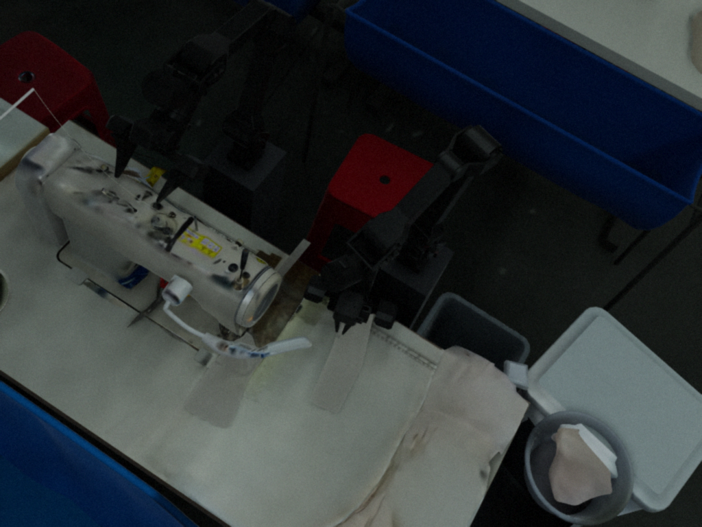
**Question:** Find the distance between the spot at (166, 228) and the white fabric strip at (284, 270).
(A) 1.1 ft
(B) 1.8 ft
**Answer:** (A) 1.1 ft

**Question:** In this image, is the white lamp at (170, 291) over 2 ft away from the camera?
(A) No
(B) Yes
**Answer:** (B) Yes

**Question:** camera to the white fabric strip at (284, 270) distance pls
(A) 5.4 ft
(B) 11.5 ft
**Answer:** (A) 5.4 ft

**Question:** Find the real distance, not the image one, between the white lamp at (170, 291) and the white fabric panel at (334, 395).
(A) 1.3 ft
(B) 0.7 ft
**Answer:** (A) 1.3 ft

